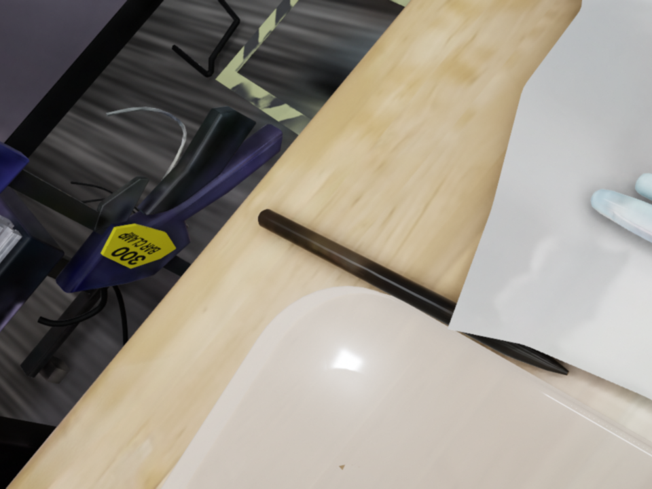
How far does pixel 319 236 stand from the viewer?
27.7 cm

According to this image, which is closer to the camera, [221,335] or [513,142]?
[513,142]

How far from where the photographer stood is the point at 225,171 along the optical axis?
543mm

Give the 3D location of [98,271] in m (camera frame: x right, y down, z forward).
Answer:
(-0.172, 0.020, 0.495)

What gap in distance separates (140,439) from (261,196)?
122 mm

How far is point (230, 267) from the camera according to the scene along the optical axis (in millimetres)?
303

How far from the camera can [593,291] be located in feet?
0.720

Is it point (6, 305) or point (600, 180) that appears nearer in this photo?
point (600, 180)

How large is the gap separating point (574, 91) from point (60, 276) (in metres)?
0.399

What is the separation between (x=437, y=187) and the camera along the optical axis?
27.0 centimetres

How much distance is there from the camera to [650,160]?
0.232 meters

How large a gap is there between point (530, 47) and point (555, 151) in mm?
63

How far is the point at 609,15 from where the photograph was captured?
23.9cm

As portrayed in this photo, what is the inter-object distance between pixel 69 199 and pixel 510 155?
33.5 centimetres

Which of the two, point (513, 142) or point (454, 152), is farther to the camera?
point (454, 152)

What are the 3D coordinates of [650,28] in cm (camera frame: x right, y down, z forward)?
(12.1, -8.1, 23.8)

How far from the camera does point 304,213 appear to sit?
295 millimetres
